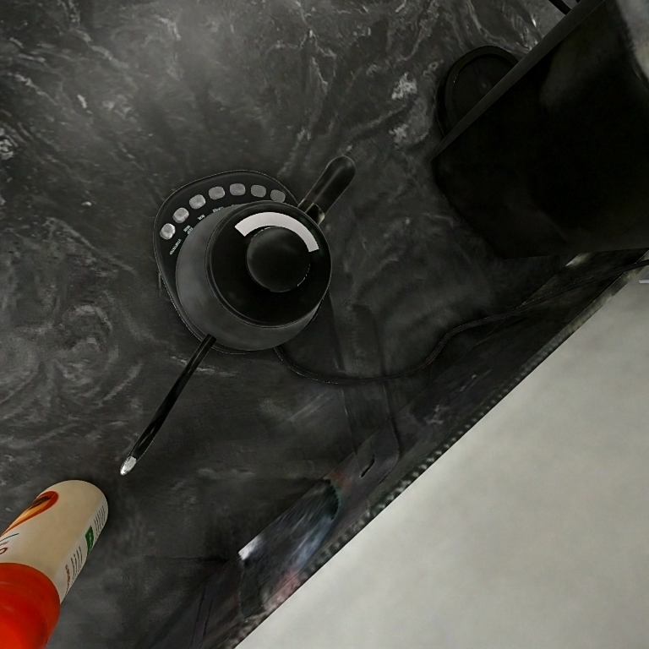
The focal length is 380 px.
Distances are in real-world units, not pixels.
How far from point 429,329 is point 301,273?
31.6 cm

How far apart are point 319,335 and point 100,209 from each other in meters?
0.261

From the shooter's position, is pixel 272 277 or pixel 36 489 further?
pixel 36 489

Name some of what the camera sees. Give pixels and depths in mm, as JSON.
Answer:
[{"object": "creamer bottle", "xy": [40, 529], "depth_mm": 301}, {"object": "kettle base cord", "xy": [387, 378], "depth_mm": 467}, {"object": "kettle lid", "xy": [263, 254], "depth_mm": 203}, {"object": "black kettle", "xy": [253, 335], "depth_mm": 282}]

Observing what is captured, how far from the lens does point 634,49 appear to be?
227 mm

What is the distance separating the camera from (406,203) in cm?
46.8

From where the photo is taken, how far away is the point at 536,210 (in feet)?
1.272

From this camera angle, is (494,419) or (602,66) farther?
(494,419)

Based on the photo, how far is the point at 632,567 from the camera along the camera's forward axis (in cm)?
21.5

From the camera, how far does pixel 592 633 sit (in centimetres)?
20.1

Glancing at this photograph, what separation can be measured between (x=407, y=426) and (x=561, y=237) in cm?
26.3

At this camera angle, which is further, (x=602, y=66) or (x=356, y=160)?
(x=356, y=160)

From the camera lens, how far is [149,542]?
41.0 cm

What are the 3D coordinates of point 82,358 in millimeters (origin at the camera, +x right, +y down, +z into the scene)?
(-245, 35, 384)

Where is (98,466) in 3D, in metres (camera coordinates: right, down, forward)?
(-0.234, 0.148, 0.393)

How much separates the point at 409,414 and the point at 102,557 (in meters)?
0.368

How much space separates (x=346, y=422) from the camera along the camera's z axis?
1.519 feet

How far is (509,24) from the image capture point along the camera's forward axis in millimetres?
493
